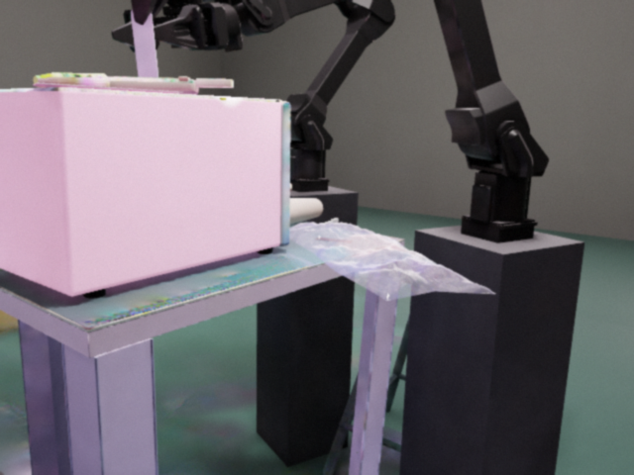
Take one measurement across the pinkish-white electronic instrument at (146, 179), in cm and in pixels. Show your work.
True size ~ 14.2 cm
Edge pixels: (146, 92), (146, 278)
Apparent size = 278 - 92 = 186 px
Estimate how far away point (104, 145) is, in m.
0.398
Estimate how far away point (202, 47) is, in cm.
80.1
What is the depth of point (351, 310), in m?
1.094
